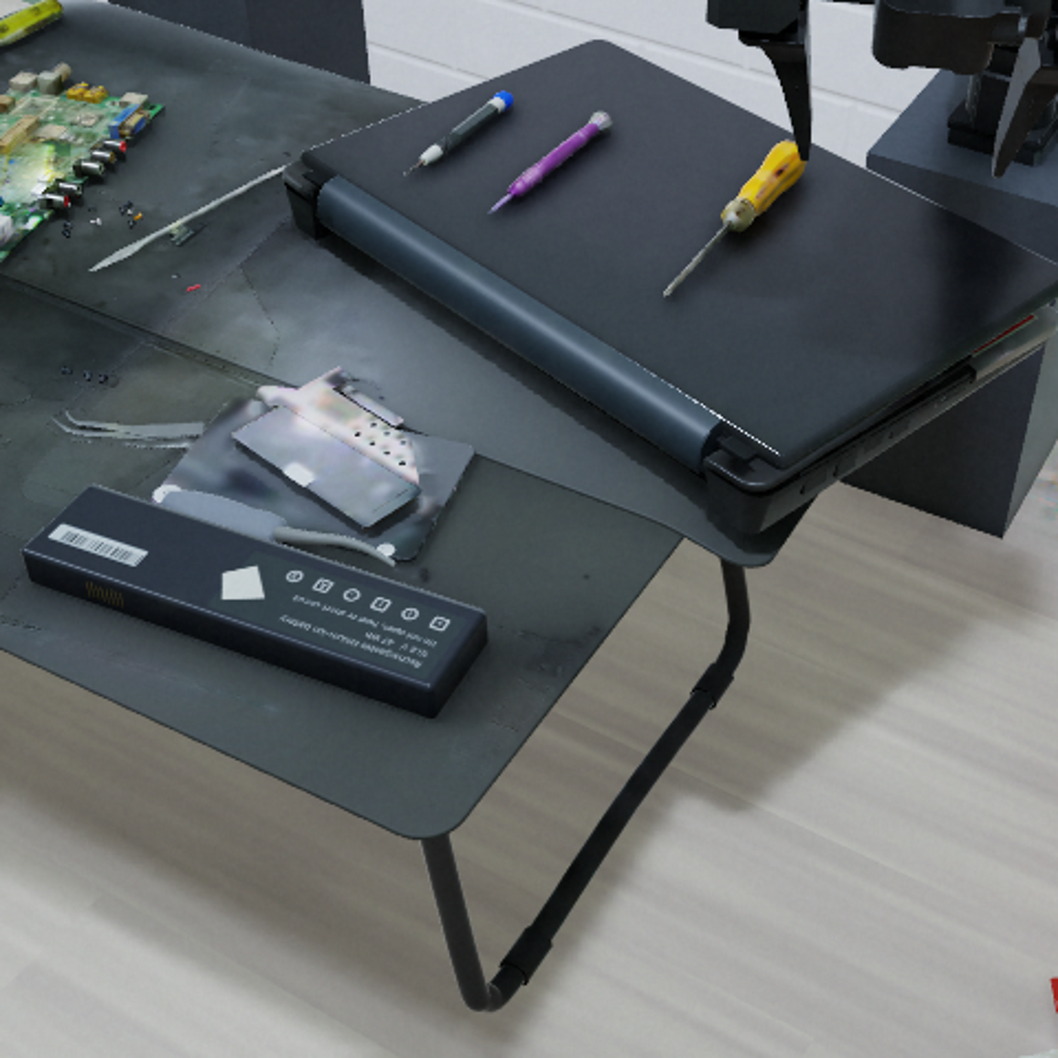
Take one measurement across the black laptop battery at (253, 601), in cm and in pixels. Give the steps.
Real size ≈ 5.4 cm
Edge pixels: (236, 652), (273, 542)
Apparent size = √((273 − 236)² + (652 − 542)²) = 116 px
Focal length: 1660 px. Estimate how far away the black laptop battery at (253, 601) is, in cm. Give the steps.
Distance = focal length × real size ÷ apparent size = 1660 × 5.4 ÷ 116 = 77.3 cm
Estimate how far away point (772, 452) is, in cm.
76.1
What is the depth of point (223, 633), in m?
0.714
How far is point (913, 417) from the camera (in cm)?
83.1
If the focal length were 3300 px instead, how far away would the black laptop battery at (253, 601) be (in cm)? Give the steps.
Distance = focal length × real size ÷ apparent size = 3300 × 5.4 ÷ 116 = 153.6 cm
